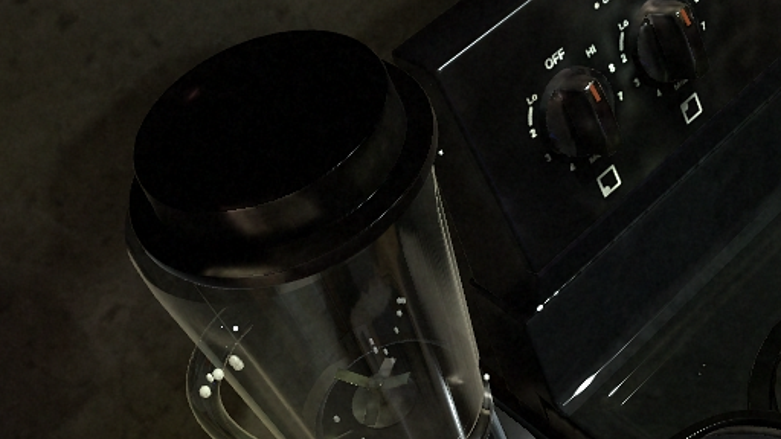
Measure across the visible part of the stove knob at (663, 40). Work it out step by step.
Real size ≈ 4.0 cm
Endpoints: (630, 50), (699, 31)
Size in the image = √((699 − 630)² + (50 − 31)²) = 72 px
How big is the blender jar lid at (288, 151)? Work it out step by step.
Real size ≈ 14.6 cm
Endpoints: (132, 230), (420, 86)
Size in the image = √((420 − 132)² + (230 − 86)²) = 322 px
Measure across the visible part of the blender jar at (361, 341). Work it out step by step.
Real size ≈ 14.3 cm
Endpoints: (187, 366), (471, 327)
Size in the image = √((471 − 187)² + (366 − 327)²) = 287 px
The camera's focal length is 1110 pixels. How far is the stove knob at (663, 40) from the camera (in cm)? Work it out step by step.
Distance from the camera = focal length × real size / size in the image = 1110 × 4.0 / 72 = 61.7 cm
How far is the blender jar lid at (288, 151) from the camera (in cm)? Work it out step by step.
Distance from the camera = focal length × real size / size in the image = 1110 × 14.6 / 322 = 50.3 cm
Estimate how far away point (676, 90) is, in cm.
65.1
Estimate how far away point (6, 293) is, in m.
0.568
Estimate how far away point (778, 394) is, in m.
0.693
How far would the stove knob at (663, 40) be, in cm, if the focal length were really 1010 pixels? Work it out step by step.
Distance from the camera = focal length × real size / size in the image = 1010 × 4.0 / 72 = 56.1 cm
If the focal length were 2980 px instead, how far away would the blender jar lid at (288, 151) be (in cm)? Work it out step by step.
Distance from the camera = focal length × real size / size in the image = 2980 × 14.6 / 322 = 135.1 cm
